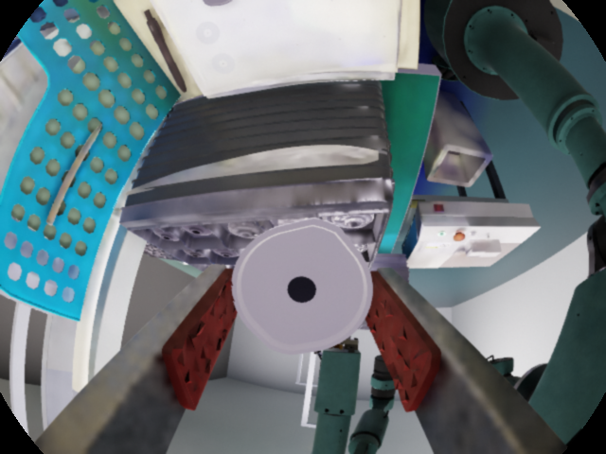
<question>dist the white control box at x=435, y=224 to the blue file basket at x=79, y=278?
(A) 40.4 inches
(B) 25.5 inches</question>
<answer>(B) 25.5 inches</answer>
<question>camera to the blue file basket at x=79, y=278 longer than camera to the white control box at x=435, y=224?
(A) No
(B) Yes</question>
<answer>(A) No</answer>
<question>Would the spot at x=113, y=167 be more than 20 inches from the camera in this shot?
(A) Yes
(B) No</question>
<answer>(B) No</answer>
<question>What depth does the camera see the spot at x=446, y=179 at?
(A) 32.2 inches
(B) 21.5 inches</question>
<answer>(A) 32.2 inches</answer>
